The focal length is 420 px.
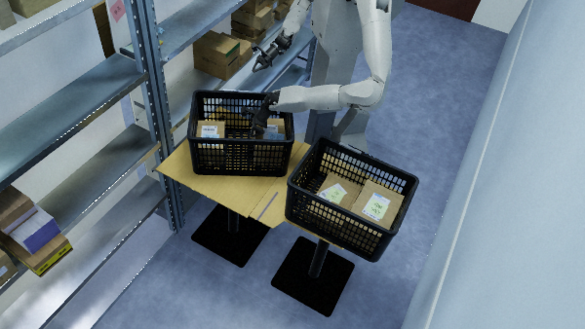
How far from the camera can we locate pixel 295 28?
7.047 ft

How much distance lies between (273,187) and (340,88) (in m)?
0.58

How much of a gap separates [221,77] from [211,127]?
1.267 ft

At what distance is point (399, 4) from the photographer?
2014mm

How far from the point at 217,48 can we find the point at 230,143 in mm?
649

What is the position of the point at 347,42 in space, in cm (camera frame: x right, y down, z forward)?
(26.8, -59.8, 208.8)

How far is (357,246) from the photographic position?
5.975 ft

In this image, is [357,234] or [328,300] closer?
[357,234]

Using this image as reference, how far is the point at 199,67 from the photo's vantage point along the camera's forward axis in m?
2.35

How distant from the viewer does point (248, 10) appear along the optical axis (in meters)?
2.42

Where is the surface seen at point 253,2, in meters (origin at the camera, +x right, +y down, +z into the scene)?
(-0.217, -0.909, 2.365)

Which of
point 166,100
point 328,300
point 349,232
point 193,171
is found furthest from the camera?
point 328,300

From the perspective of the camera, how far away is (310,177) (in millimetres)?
2051

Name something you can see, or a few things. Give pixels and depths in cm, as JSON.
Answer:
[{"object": "brown box", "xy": [221, 59], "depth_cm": 222.8}, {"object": "black plastic crate", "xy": [320, 141], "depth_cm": 192.1}, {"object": "flat tan board", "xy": [240, 194], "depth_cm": 197.3}]

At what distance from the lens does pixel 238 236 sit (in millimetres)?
2660

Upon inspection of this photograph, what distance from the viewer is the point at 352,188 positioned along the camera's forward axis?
194.4 centimetres

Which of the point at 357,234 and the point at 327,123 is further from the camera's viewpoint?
the point at 327,123

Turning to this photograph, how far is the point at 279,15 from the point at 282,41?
761mm
